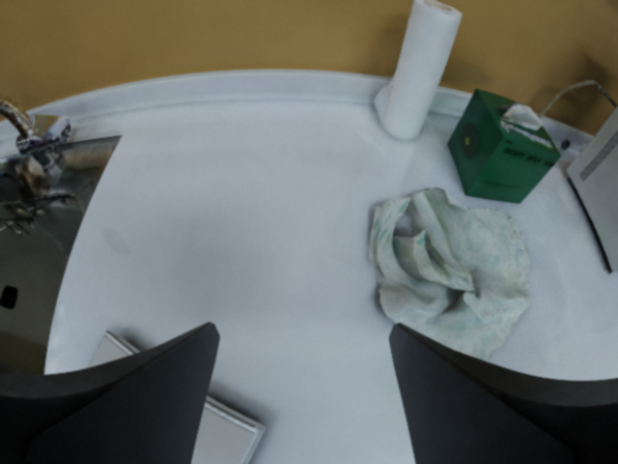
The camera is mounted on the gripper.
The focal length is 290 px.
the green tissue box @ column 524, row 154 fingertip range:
359 mm
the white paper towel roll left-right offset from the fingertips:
141 mm right
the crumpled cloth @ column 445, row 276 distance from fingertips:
213 mm
